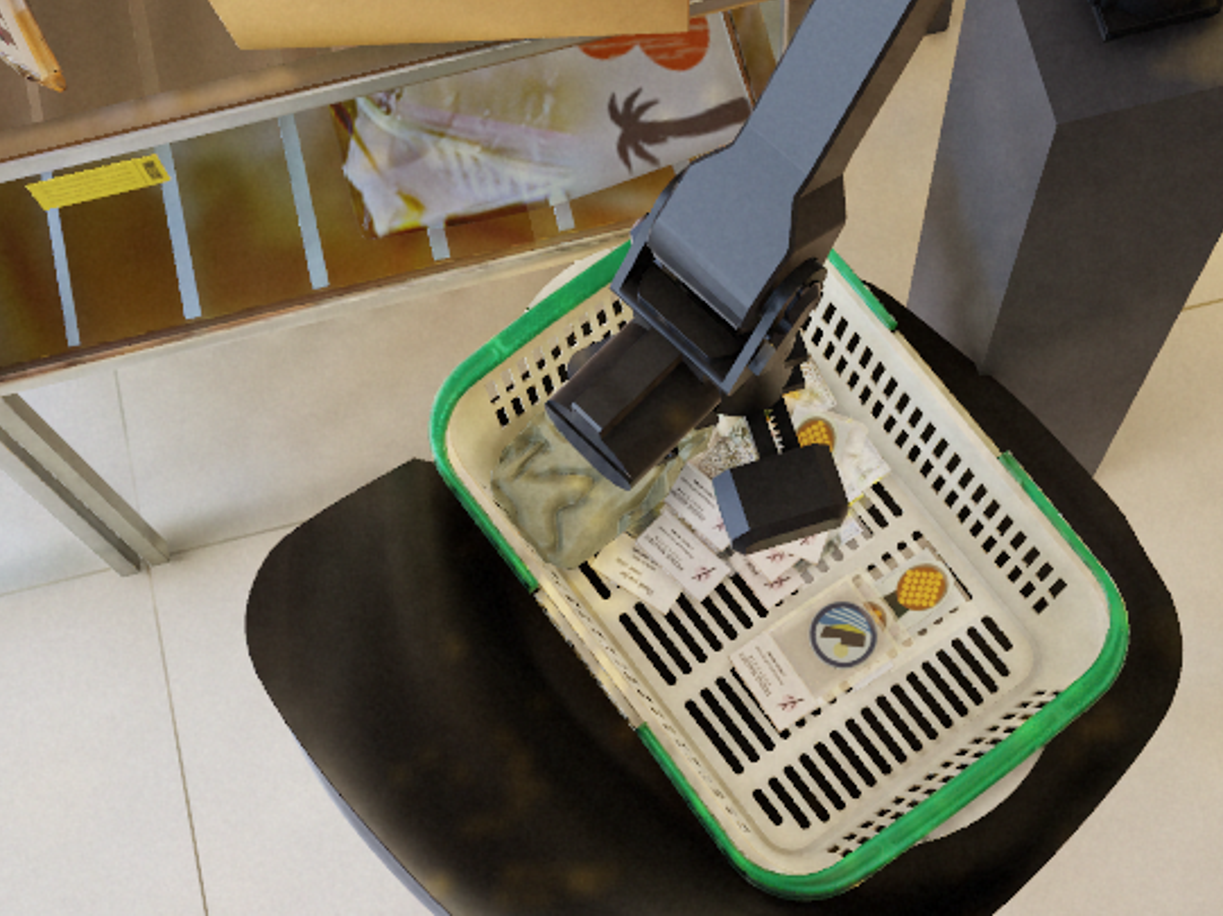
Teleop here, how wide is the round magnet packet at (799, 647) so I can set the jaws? ~0.06 m
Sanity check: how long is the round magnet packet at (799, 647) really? ~0.10 m
